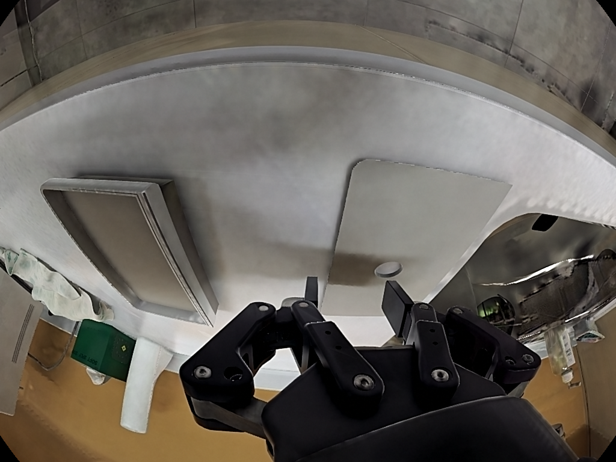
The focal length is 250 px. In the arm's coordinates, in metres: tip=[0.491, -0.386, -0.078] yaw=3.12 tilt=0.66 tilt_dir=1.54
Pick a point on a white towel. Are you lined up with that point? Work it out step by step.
White towel: at (66, 296)
Going straight down, the gripper lands at: (349, 273)
Offset right in the picture ~ -0.394 m
Offset up in the picture ~ -0.131 m
Picture right, in the arm's axes = (cos(yaw), sin(yaw)) = (cos(3.12), sin(3.12)) = (-1.000, 0.022)
Picture up, in the arm's axes = (-sin(yaw), cos(yaw)) = (-0.022, -1.000)
Move = offset right * picture right + offset up * picture up = -0.394 * (-1.000, 0.022) + (-0.131) * (-0.022, -1.000) = (0.397, 0.122) m
New position = tip + move = (0.491, -0.386) + (0.397, 0.122) = (0.888, -0.264) m
Length of the move = sqrt(0.397**2 + 0.122**2) = 0.415 m
Lined up (within 0.02 m)? 0.415 >= 0.02, so no
